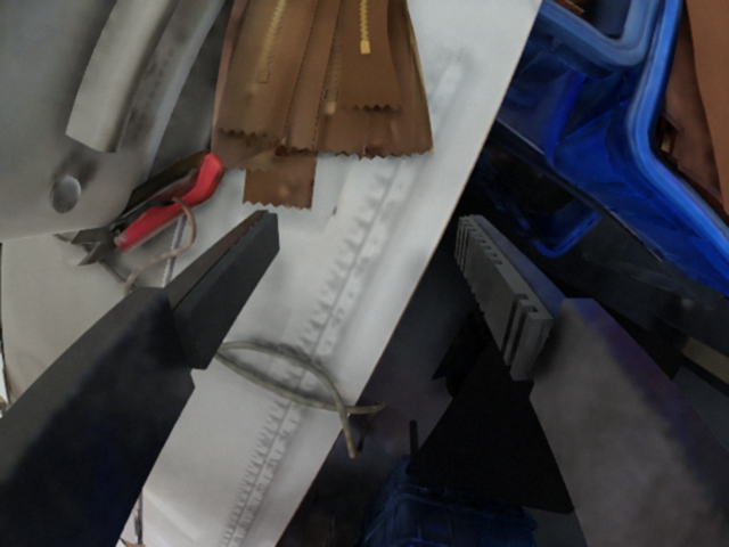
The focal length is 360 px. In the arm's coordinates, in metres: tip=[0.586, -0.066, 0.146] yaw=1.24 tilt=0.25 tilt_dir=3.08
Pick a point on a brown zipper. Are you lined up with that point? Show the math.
Brown zipper: at (275, 63)
Where the gripper would land: (377, 223)
Offset right in the picture ≈ -0.043 m
Offset up in the picture ≈ 0.067 m
Picture right, in the arm's axes = (cos(yaw), sin(yaw)) = (cos(1.24), sin(1.24)) = (0.325, 0.946)
Picture up, in the arm's axes = (-sin(yaw), cos(yaw)) = (-0.946, 0.325)
Move = offset right * picture right + offset up * picture up = -0.043 * (0.325, 0.946) + 0.067 * (-0.946, 0.325) = (-0.077, -0.019) m
Target = tip + move = (0.586, -0.066) + (-0.077, -0.019) = (0.509, -0.085) m
Distance to move = sqrt((-0.077)^2 + (-0.019)^2) = 0.079 m
Lined up (within 0.02 m)? 0.079 >= 0.02, so no
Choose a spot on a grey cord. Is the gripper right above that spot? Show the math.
Grey cord: at (370, 416)
Where the gripper would land: (377, 223)
Offset right in the picture ≈ -0.001 m
Offset up in the picture ≈ -0.114 m
Picture right, in the arm's axes = (cos(yaw), sin(yaw)) = (cos(1.24), sin(1.24)) = (0.325, 0.946)
Picture up, in the arm's axes = (-sin(yaw), cos(yaw)) = (-0.946, 0.325)
Move = offset right * picture right + offset up * picture up = -0.001 * (0.325, 0.946) + (-0.114) * (-0.946, 0.325) = (0.108, -0.038) m
Target = tip + move = (0.586, -0.066) + (0.108, -0.038) = (0.694, -0.104) m
Distance to move = sqrt(0.108^2 + (-0.038)^2) = 0.114 m
Lined up (within 0.02 m)? 0.114 >= 0.02, so no
